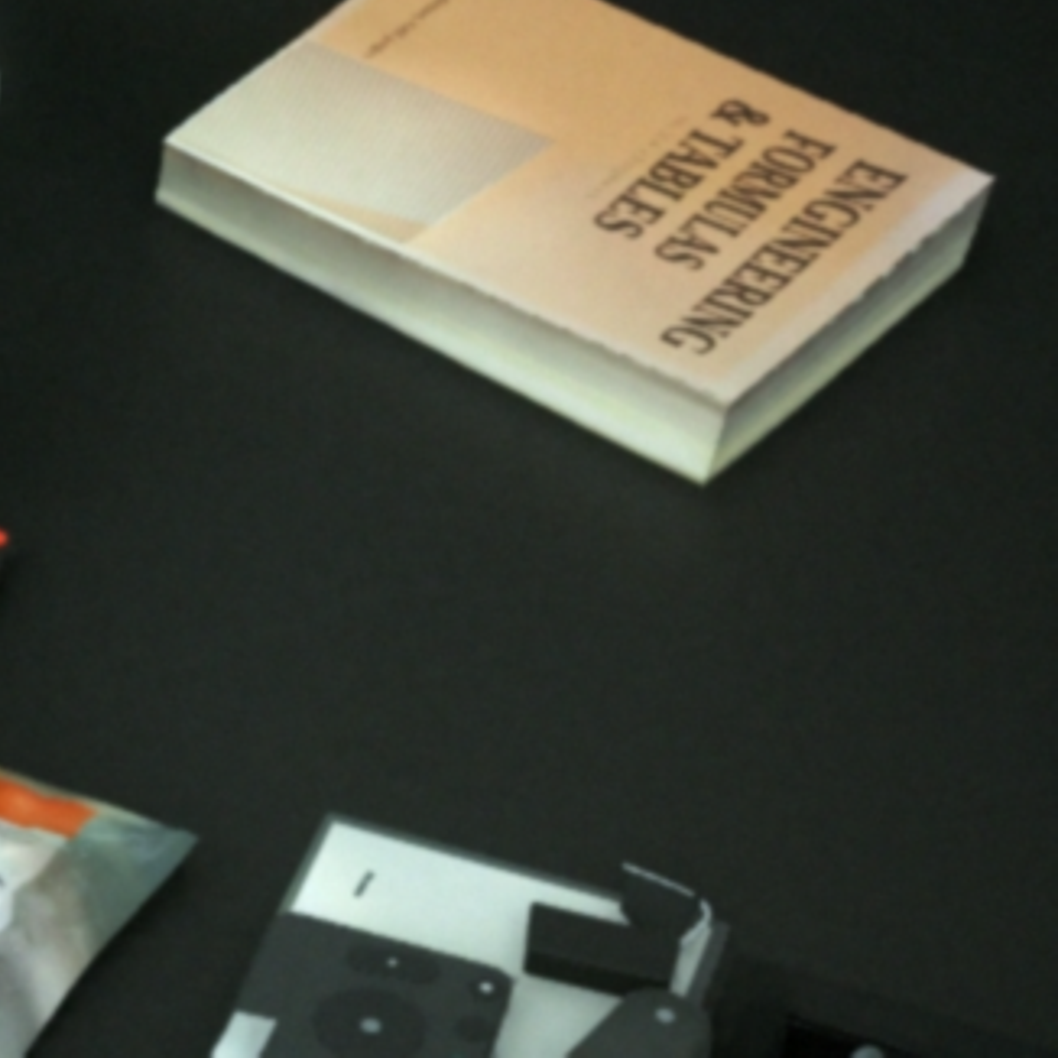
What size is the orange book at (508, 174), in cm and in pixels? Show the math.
Actual span: about 25.0 cm
Opposite edges: (263, 61), (872, 342)
Span in the image = sqrt((872 - 263)^2 + (342 - 61)^2) = 671 px
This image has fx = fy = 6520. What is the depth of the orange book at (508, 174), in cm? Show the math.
Distance = focal length * actual span / span in the image = 6520 * 25.0 / 671 = 242.9 cm
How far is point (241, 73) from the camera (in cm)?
249.0
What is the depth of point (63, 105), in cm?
246.4
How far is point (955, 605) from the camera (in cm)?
226.8
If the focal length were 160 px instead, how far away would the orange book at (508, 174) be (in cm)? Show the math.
Distance = focal length * actual span / span in the image = 160 * 25.0 / 671 = 6.0 cm
